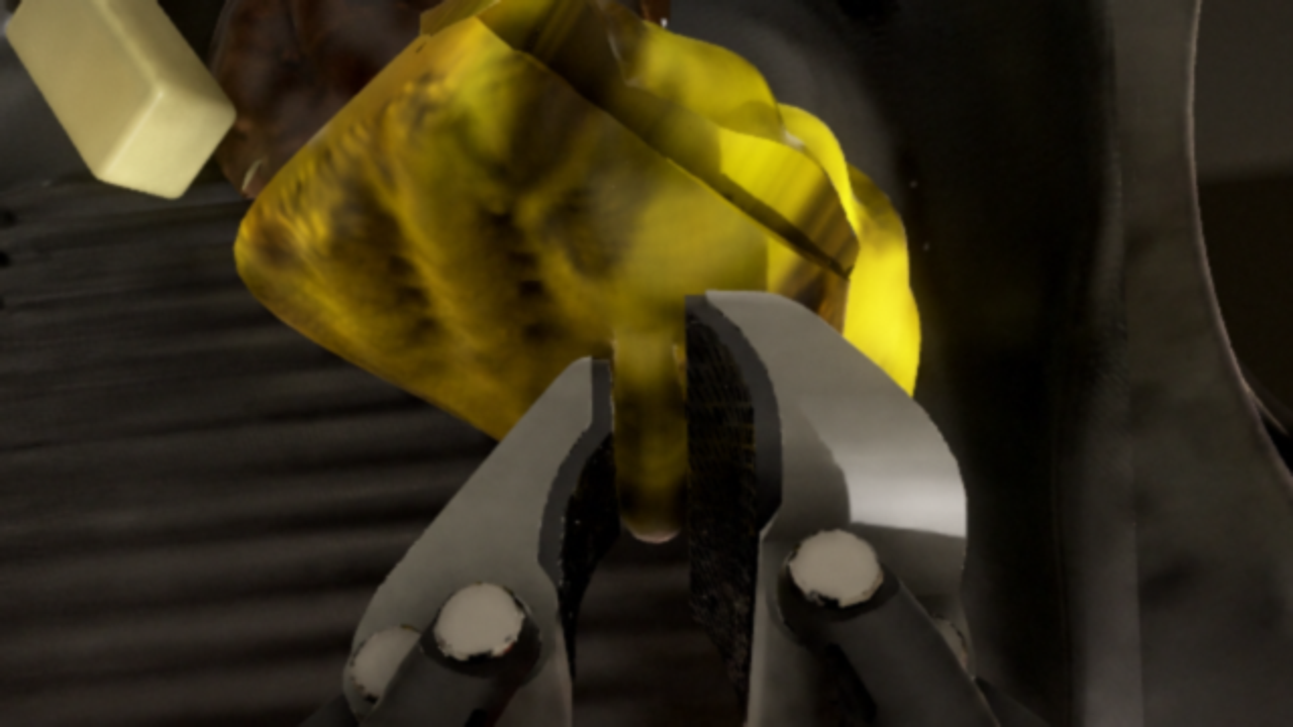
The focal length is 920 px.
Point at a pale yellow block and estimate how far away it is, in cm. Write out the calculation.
Location: (150, 89)
Endpoints: (63, 127), (183, 36)
Span in the image = √((183 - 63)² + (127 - 36)²) = 151 px
Actual span ≈ 5.5 cm
Depth = focal length × actual span / span in the image = 920 × 5.5 / 151 = 33.5 cm
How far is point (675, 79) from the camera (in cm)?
13.5
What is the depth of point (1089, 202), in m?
0.254
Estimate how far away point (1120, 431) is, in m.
0.255
